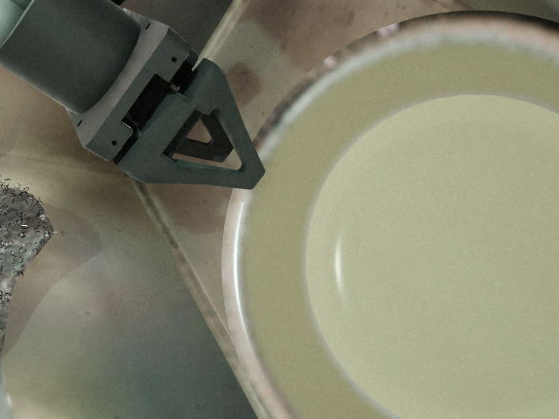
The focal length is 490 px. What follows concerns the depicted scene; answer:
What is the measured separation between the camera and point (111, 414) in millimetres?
329

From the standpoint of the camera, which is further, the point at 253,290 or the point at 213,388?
the point at 213,388

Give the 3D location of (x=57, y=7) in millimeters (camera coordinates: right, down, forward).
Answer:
(-94, -86, 201)

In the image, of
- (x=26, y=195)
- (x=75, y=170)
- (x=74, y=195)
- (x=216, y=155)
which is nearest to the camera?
(x=216, y=155)

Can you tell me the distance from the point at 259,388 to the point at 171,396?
4.12 inches

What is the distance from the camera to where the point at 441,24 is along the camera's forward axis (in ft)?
0.828

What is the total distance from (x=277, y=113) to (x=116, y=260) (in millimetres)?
227

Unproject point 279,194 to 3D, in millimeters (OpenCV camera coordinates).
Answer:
(0, -11, 343)

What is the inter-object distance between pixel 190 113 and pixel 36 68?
7.1 cm

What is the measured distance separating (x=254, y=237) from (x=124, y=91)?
156 mm

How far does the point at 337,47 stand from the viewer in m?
0.408

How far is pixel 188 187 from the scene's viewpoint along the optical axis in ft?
1.658

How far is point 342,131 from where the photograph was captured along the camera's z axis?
1.105 feet

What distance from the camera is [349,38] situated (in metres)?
0.401

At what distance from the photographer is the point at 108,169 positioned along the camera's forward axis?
21.26 inches

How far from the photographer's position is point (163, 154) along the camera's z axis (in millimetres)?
235

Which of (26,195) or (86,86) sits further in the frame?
(26,195)
